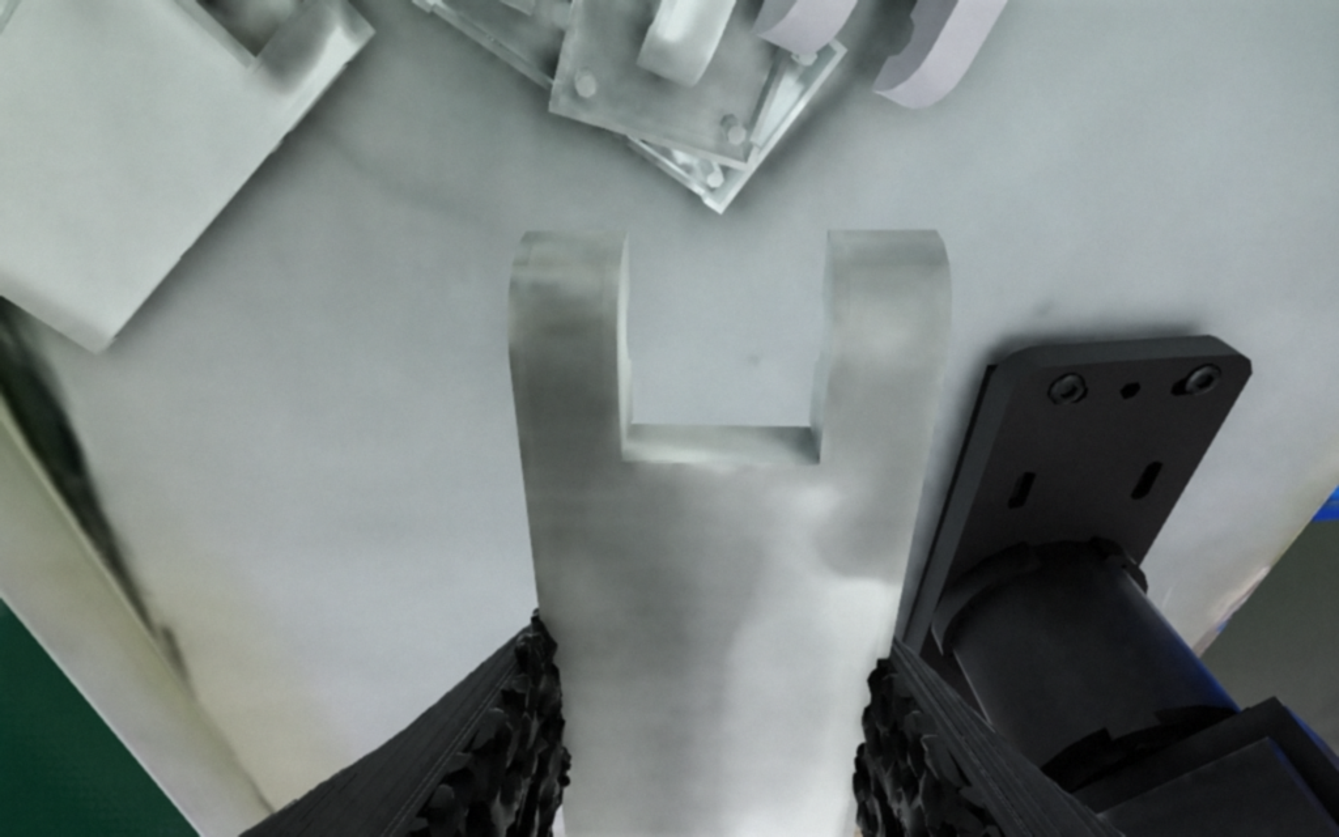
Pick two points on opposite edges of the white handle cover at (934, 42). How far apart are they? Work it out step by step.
Real span ≈ 1.2 cm
Endpoints: (914, 31), (970, 62)
Apparent span = √((970 − 914)² + (62 − 31)²) = 64 px
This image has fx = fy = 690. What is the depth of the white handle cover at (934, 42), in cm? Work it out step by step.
Distance from the camera = focal length × real span / apparent span = 690 × 1.2 / 64 = 12.9 cm
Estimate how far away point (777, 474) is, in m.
0.070
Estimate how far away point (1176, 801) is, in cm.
15.3
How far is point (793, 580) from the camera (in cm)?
7.7
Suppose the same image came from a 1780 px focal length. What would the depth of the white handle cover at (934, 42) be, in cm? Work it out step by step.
Distance from the camera = focal length × real span / apparent span = 1780 × 1.2 / 64 = 33.4 cm
